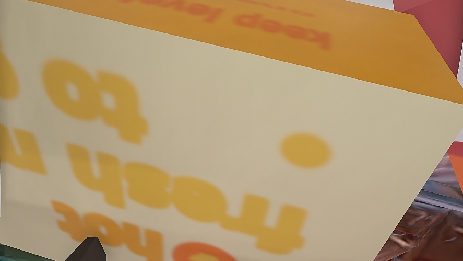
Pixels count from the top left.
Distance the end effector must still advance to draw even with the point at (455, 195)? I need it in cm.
7.7
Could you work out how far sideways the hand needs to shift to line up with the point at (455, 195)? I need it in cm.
right: 14.4
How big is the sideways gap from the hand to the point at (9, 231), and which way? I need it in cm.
left: 7.9
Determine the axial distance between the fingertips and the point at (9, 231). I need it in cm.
0.9
